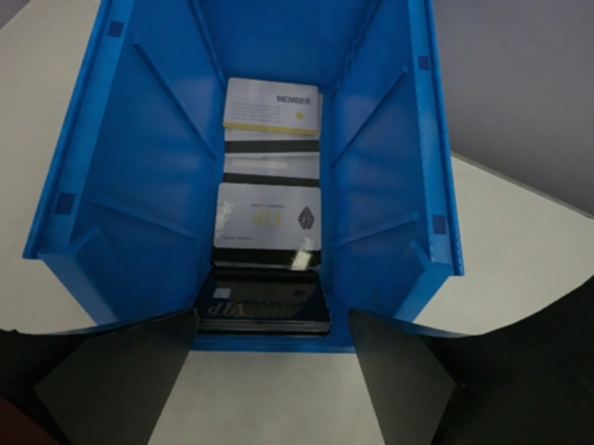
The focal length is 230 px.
**How far does the black card at pixel [250, 284] lie from the point of view of this shot in centimeters?**
Looks like 16.5 centimetres.

**At what distance from the camera does the point at [140, 301] appear in centimeters?**
11.5 centimetres.

**From the camera, how far is the point at [496, 394] in centimeters?**
That's 4.5 centimetres.

**the depth at the point at [221, 18] in centimeters?**
The depth is 17.3 centimetres.

**Check if the point at [8, 260] is closer to camera than the point at [445, 139]. Answer yes or no.**
no

**what's the real distance the black card at pixel [250, 284] to the point at [445, 139]
I need it in centimeters.**
Looks like 14.2 centimetres.

**What's the depth to the point at [568, 254] in centimeters?**
Looks like 22.5 centimetres.

**I want to know how far the point at [221, 18] is from the point at [140, 301]. I need it in centimeters.**
Around 20.7 centimetres, point to point.

